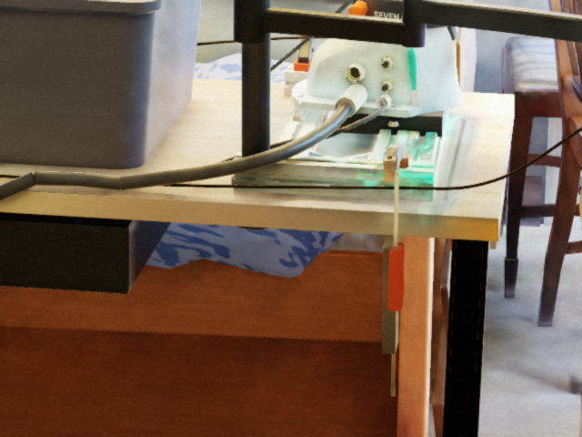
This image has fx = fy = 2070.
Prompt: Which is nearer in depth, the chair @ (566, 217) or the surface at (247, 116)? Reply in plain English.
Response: Closer: the surface at (247, 116)

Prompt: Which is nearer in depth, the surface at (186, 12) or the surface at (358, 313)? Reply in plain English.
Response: Closer: the surface at (186, 12)

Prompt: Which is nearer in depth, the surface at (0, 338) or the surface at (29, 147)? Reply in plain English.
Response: Closer: the surface at (29, 147)

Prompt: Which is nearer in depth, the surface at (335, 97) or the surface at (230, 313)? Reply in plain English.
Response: Closer: the surface at (335, 97)

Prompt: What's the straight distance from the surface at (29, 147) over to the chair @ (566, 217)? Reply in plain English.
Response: It comes to 188 cm.

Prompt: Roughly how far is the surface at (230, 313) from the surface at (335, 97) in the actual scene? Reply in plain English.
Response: Around 74 cm.

